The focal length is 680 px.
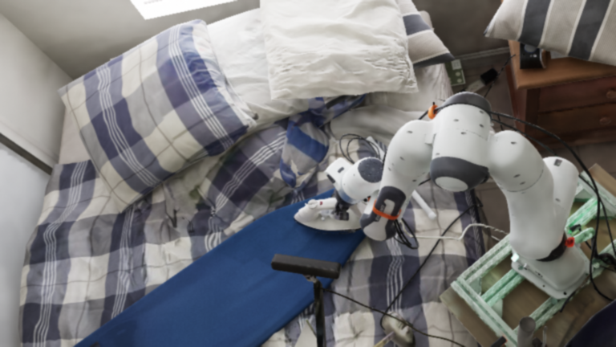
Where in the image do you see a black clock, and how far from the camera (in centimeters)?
(538, 58), 225.8 centimeters

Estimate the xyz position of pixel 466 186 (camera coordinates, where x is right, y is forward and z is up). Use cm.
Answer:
(32.4, 139.7, -2.7)

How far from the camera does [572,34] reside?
215.6 cm

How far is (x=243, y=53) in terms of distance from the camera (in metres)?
2.337

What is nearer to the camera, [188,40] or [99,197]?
[188,40]

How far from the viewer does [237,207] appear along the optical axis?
2.281 metres

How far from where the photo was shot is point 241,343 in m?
2.107

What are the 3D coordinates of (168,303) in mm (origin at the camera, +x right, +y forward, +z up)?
(-448, 2203, -417)

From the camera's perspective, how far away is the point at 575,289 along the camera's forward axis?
1.840 metres

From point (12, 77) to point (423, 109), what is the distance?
5.134 feet

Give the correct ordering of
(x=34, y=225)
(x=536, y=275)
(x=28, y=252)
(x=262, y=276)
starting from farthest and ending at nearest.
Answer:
(x=34, y=225) → (x=28, y=252) → (x=262, y=276) → (x=536, y=275)

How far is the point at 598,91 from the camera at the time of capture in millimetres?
2429

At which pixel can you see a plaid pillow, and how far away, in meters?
(152, 115), 2.184 meters

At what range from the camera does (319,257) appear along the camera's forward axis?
216.2 centimetres

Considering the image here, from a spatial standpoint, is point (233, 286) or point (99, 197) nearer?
point (233, 286)

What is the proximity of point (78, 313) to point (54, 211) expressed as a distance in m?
0.418

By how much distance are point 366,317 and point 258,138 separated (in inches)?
26.75

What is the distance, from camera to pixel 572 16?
2145mm

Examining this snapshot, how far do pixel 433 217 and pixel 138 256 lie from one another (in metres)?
1.002
